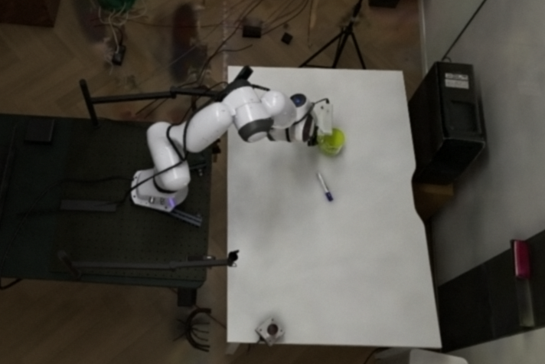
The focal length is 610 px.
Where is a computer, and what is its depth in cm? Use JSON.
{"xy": [438, 122], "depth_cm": 259.5}
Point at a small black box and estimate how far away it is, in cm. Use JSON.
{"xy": [41, 128], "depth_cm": 253.7}
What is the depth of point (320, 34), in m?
3.741
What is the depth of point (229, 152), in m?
2.606
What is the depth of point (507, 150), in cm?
247.1
